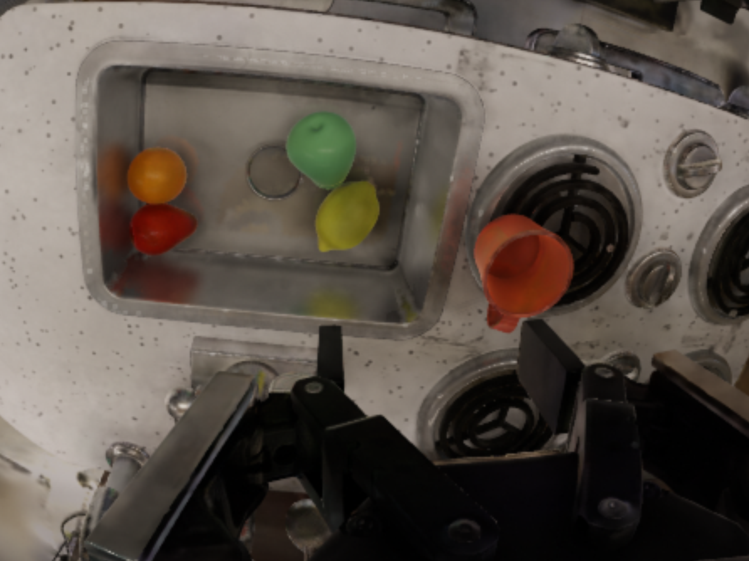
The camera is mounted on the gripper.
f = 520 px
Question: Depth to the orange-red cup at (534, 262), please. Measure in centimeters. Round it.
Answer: 33 cm

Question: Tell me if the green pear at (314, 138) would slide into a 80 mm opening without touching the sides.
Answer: yes

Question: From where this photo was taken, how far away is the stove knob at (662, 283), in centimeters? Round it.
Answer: 35 cm

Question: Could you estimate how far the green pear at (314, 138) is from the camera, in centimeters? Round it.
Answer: 33 cm

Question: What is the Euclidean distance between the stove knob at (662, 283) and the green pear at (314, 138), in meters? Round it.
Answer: 0.28 m

